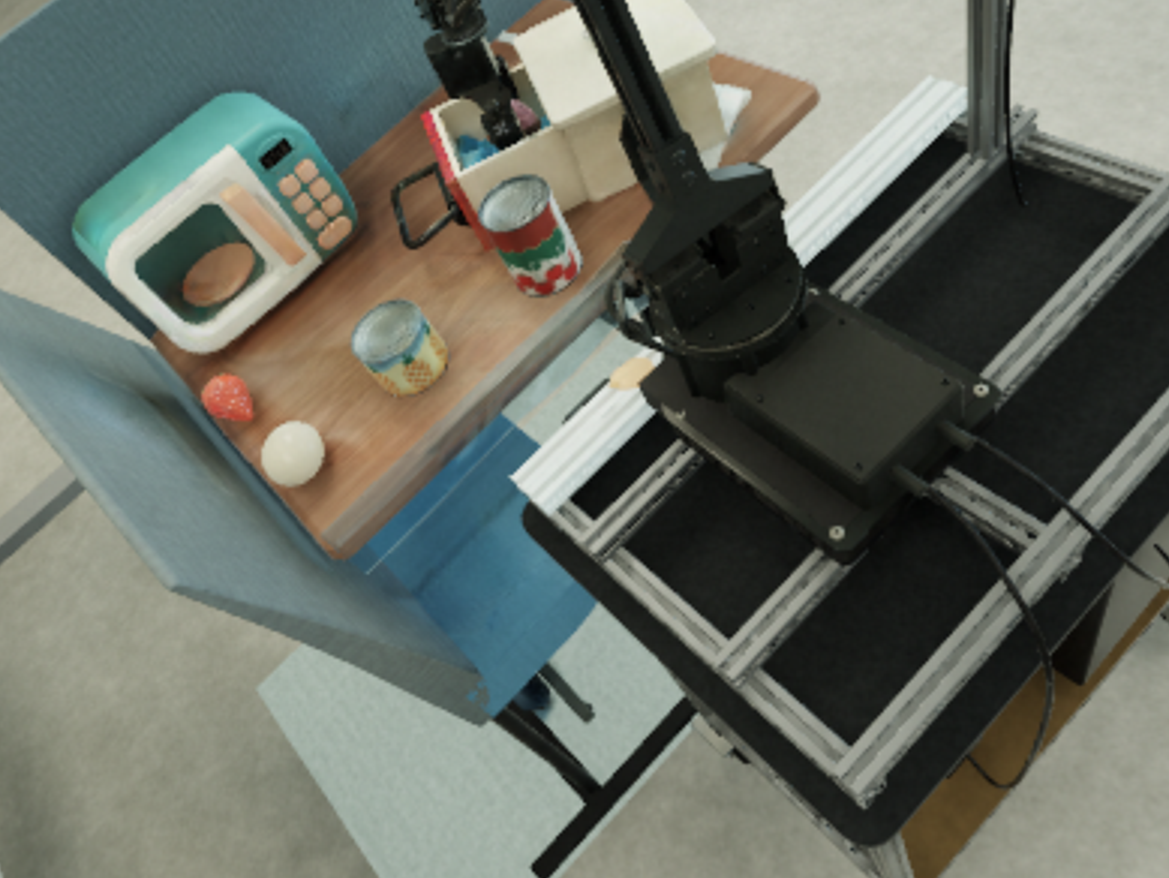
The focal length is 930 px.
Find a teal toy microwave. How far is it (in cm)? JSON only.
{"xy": [181, 263], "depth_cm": 83.1}
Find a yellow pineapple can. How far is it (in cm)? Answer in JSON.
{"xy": [392, 338], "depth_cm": 75.4}
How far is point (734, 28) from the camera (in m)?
2.013
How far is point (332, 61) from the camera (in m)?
0.944
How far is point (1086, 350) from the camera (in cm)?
64.0
